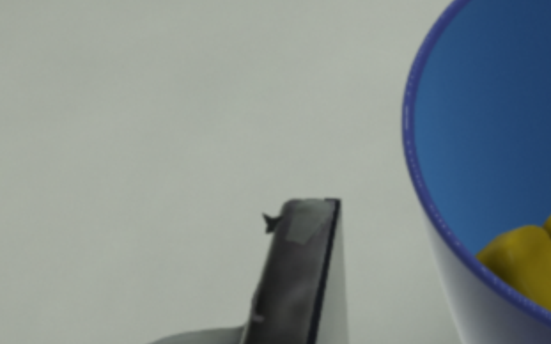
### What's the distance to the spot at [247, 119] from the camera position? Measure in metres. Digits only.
0.286

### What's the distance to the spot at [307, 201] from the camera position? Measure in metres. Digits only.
0.154

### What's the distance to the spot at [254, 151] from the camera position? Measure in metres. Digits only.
0.280

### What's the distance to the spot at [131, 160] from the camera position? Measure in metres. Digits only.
0.283

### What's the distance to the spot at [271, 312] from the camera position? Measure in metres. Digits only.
0.133

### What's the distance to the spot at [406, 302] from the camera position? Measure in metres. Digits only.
0.249

